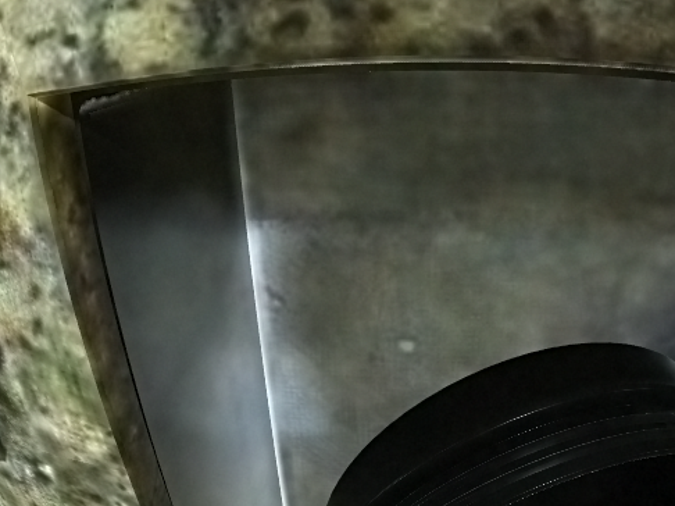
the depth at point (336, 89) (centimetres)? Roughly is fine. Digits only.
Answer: 26
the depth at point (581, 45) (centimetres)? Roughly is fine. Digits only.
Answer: 10
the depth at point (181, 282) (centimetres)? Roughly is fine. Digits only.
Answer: 21
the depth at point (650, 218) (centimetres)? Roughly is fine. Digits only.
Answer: 26
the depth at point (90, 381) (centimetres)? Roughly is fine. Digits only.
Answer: 16
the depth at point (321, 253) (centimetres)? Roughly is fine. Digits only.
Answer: 30
